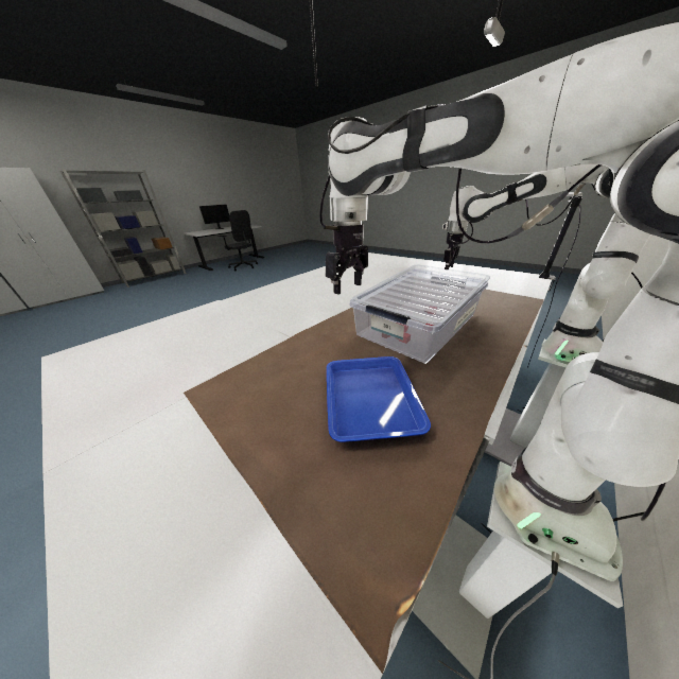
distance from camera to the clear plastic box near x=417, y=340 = 83.8 cm
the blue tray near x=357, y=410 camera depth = 70.0 cm
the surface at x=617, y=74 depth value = 23.1 cm
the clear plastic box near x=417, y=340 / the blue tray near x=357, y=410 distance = 33.8 cm
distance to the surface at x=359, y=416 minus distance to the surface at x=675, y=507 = -13.1 cm
